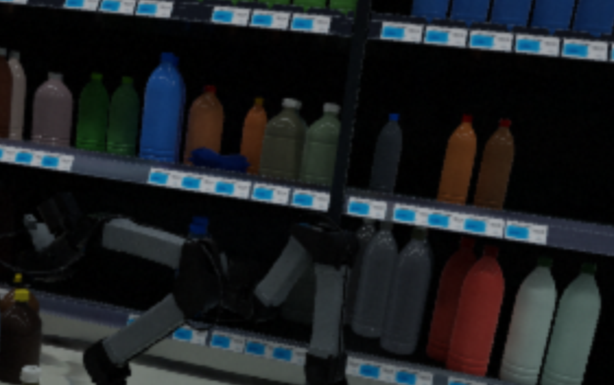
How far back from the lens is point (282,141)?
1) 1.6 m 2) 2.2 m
1) 1.6 m
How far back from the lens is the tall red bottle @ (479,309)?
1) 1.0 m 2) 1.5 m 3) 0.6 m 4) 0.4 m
2) 1.5 m
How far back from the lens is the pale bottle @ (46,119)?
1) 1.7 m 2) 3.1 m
1) 1.7 m
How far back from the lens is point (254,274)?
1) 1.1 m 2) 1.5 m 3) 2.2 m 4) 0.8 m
2) 1.5 m
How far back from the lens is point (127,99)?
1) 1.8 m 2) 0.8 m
1) 1.8 m
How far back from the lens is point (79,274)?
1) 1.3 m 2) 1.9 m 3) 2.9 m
2) 1.9 m
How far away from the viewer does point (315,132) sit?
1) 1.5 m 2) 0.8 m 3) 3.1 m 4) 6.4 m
1) 1.5 m
